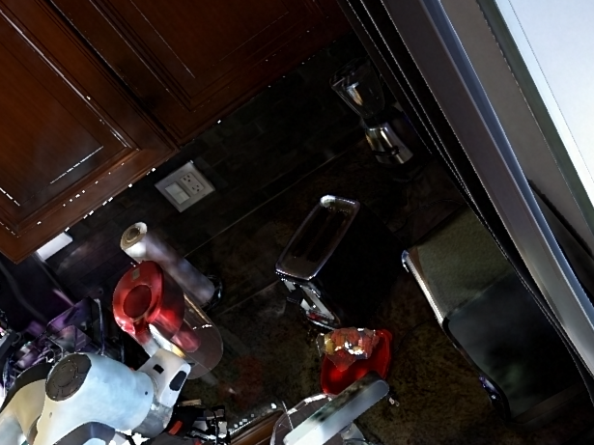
(1) Say the depth of the red water filter pitcher near (190, 342).
Solution: 180 centimetres.
(2) how far away is the blender jug near (364, 80) from the camera in this shot
Solution: 181 centimetres.
(3) Estimate depth: the point at (268, 116).
Solution: 203 centimetres.
(4) Nearer to camera: the point at (184, 279), or the black toaster near (355, 260)?
Solution: The black toaster near (355, 260).
(5) Please report the distance between the lens and the point at (282, 236).
Solution: 206 centimetres.
(6) Is it more than 60 centimetres from the camera to the point at (504, 392)?
Solution: Yes.
(7) Which is further off, the point at (316, 13) or the point at (260, 246)?
Solution: The point at (260, 246).
(8) Depth of the point at (253, 427) from the viewer?
Solution: 179 centimetres.
